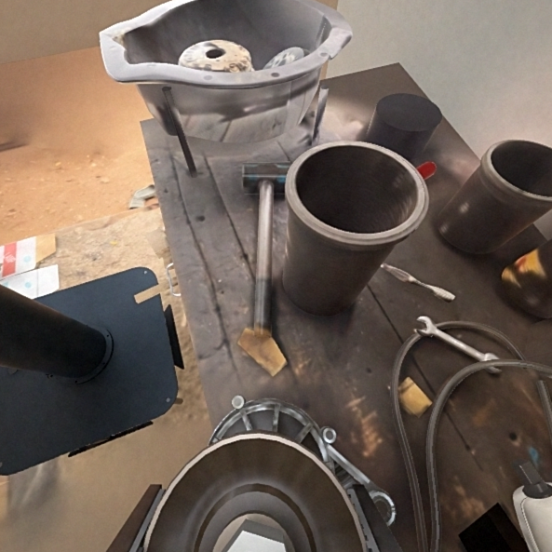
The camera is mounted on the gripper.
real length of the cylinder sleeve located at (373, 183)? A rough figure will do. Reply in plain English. Measured end to end, the cylinder sleeve located at (373, 183) is approximately 7 in.
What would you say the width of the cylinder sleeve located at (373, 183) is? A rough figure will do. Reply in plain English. To fit around the cylinder sleeve located at (373, 183), the fingers should spread 5 in.
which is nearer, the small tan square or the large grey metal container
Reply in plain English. The nearer to the camera, of the small tan square and the large grey metal container, is the small tan square.
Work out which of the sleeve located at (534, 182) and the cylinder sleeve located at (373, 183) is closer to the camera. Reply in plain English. Of the sleeve located at (534, 182) and the cylinder sleeve located at (373, 183), the one in front from the camera's view is the cylinder sleeve.
